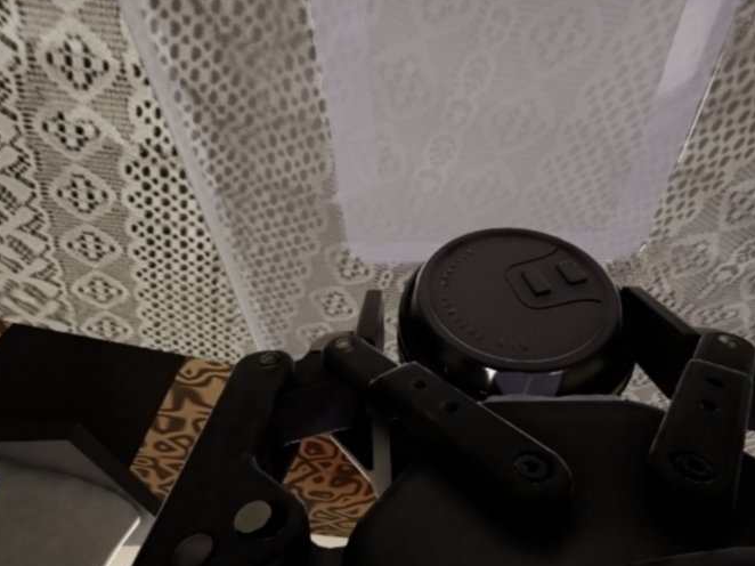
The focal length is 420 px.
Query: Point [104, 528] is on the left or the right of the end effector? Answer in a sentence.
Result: The answer is left.
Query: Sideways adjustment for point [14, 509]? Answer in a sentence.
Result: I'd say 29.6 cm left.
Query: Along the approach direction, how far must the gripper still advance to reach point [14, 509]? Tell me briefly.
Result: Roughly 6.1 cm ahead of the tips.
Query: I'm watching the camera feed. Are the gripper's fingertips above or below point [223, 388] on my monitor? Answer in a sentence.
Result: The gripper's fingertips appear above point [223, 388] in the 2D image.
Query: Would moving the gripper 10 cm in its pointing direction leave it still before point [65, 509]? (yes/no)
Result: no
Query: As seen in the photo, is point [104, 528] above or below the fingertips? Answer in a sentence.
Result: In the photo, point [104, 528] is below the fingertips.
